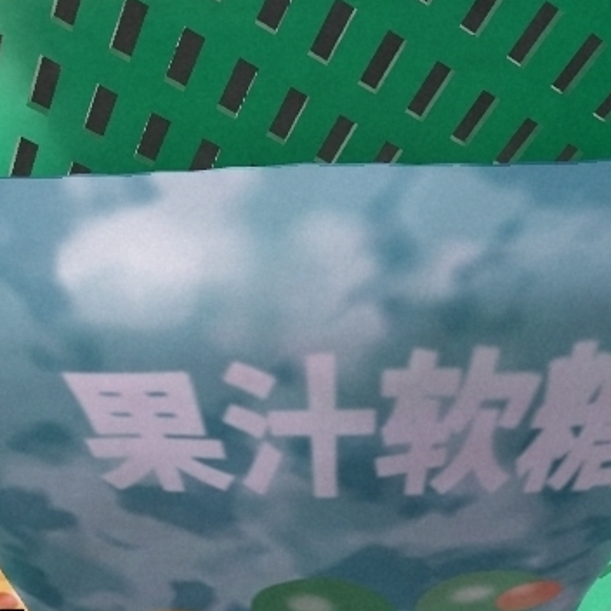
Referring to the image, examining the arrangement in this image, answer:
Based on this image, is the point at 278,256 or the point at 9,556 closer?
the point at 278,256

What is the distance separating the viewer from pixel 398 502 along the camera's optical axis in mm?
70

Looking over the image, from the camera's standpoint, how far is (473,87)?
0.09 metres

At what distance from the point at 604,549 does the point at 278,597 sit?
0.04 meters

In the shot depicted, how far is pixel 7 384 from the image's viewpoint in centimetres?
6.1

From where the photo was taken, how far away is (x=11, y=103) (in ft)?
0.30

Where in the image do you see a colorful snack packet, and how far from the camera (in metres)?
(287, 511), 0.071 metres

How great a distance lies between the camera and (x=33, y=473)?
2.72 inches

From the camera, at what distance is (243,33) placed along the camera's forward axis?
0.283 ft

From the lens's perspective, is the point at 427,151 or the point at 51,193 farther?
the point at 427,151

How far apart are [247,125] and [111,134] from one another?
18 millimetres

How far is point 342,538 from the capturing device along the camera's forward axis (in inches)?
2.91

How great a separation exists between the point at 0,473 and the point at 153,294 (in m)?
0.03

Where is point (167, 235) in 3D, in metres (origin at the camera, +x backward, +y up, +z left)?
(-0.053, 0.005, 0.010)

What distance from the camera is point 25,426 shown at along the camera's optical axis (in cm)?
6.5

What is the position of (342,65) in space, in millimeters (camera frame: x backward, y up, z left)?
(-88, 29, -5)
